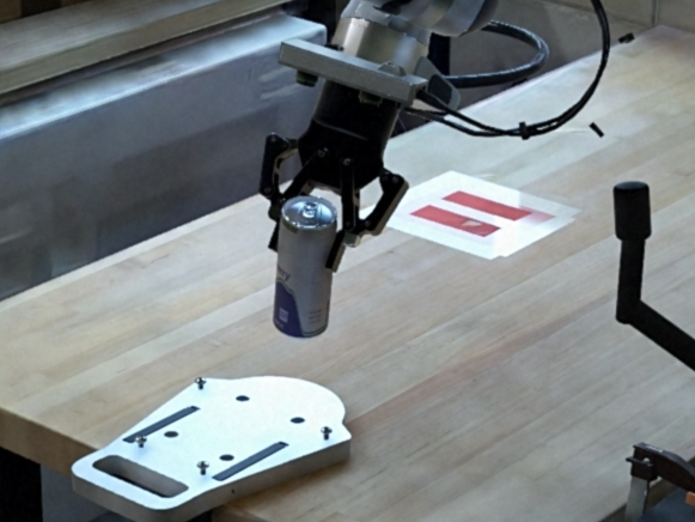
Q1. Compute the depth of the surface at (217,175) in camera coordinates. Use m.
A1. 3.54 meters.

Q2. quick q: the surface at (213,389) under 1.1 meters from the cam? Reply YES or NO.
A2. NO.

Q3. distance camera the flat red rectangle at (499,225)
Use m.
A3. 2.71 meters.

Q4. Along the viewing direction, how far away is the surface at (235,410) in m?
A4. 2.22 meters.

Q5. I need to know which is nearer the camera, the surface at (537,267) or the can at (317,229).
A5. The can at (317,229).

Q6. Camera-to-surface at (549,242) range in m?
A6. 2.67 meters.

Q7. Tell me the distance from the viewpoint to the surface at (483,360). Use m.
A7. 2.38 meters.

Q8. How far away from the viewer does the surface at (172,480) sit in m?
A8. 2.09 meters.

